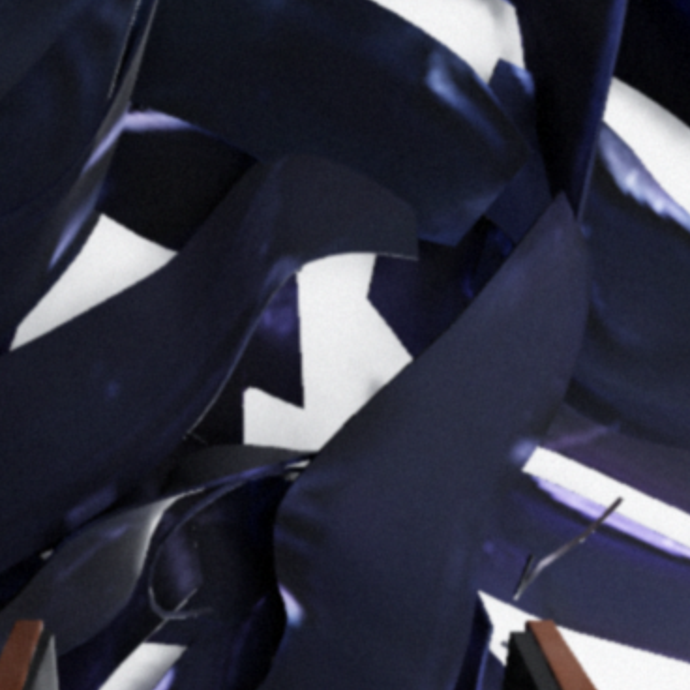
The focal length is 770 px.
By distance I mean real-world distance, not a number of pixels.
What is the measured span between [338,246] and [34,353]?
88 millimetres

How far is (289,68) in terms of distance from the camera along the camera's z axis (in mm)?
202

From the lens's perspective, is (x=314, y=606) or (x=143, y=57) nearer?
(x=143, y=57)

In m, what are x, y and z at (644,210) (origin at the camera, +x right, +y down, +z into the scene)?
(0.091, -0.043, 0.253)

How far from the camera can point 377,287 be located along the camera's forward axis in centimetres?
24.7

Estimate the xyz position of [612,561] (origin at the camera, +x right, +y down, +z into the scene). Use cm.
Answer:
(9.1, 7.3, 30.5)

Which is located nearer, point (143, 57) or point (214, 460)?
point (143, 57)

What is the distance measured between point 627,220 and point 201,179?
134 mm

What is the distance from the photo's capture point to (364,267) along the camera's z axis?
24.6cm

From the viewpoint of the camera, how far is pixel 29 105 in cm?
17.1

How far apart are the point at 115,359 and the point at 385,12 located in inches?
4.74

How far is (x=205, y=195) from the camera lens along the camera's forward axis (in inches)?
8.51

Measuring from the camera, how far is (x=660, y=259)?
261mm

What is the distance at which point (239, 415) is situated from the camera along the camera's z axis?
0.809 ft

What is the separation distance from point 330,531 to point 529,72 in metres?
0.14

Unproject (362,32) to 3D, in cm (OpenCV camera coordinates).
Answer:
(0.5, -8.5, 20.2)

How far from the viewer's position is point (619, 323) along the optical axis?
269 mm

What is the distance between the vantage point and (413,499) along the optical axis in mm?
213

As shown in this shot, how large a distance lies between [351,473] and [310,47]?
0.11 metres
